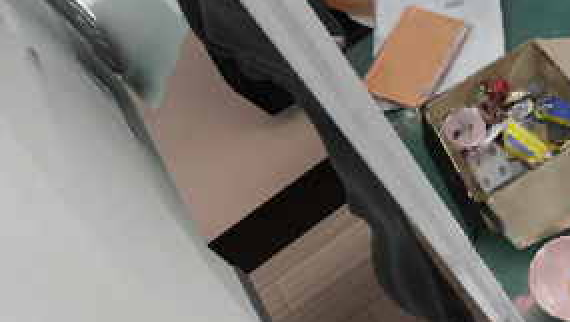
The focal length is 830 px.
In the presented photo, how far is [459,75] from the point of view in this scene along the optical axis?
1.71 meters

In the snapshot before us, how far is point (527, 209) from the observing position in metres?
1.43

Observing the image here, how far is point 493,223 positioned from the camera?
149.5cm

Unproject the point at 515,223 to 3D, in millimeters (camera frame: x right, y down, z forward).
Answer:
(403, 109, 1435)

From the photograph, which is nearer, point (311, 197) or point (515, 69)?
point (515, 69)

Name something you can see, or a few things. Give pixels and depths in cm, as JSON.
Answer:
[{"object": "orange book", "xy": [411, 79], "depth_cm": 172.8}, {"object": "pink cup", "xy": [461, 137], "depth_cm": 157.7}]

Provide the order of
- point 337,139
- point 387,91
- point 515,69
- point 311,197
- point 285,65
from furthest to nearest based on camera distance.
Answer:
point 311,197 → point 387,91 → point 515,69 → point 337,139 → point 285,65

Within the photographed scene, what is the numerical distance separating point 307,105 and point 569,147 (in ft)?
2.63

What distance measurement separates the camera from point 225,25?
0.58m

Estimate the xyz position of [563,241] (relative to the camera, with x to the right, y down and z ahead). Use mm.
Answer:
(476, 137, 1400)

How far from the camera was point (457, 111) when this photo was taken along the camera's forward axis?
1536 mm

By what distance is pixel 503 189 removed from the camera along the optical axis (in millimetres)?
1425

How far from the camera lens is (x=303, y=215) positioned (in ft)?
8.33

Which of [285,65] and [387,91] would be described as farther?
[387,91]

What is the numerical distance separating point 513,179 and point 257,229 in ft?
3.73

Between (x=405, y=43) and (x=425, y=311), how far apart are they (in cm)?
98.4

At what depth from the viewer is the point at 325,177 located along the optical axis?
2.46 m

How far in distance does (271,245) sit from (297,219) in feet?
0.39
